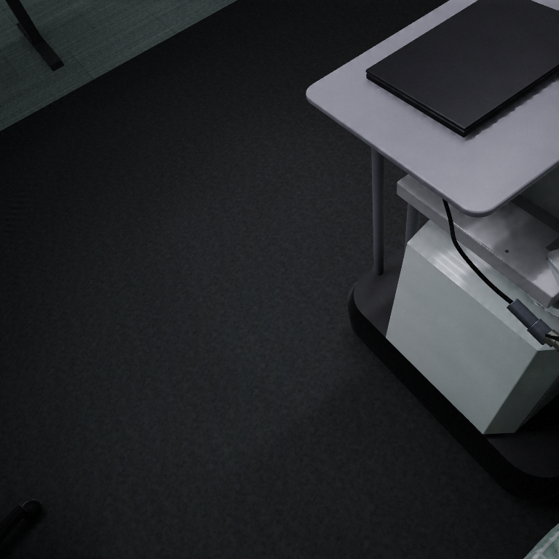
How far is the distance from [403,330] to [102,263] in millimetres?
1183

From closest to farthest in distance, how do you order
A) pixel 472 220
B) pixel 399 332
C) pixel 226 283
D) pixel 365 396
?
pixel 472 220
pixel 399 332
pixel 365 396
pixel 226 283

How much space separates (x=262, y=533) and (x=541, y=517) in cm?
65.7

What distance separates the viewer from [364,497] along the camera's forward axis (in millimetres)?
1282

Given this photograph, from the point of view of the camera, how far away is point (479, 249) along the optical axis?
0.848m

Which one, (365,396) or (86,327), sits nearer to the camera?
(365,396)

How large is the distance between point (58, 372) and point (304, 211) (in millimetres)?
990

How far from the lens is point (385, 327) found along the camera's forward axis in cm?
132.5

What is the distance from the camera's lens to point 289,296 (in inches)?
65.34

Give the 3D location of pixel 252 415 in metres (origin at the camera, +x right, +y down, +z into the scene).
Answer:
(-0.075, 0.386, 1.458)

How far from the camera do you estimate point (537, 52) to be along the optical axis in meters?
0.836

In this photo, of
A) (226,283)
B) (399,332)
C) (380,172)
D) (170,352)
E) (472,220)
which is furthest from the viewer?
(226,283)

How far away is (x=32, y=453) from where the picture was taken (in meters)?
1.525

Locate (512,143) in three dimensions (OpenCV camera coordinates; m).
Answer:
(0.344, -0.202, 0.762)

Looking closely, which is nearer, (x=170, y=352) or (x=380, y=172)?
(x=380, y=172)

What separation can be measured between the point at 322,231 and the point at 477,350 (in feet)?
2.858

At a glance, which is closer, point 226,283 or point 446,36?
point 446,36

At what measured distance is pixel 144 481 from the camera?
4.634ft

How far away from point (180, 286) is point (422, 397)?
2.921 ft

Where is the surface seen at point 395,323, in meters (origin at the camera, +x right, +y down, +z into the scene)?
(0.274, 0.104, 1.218)

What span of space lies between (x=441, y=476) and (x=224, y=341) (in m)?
0.728

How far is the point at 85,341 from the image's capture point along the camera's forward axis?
1.716m

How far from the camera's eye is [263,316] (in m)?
1.637
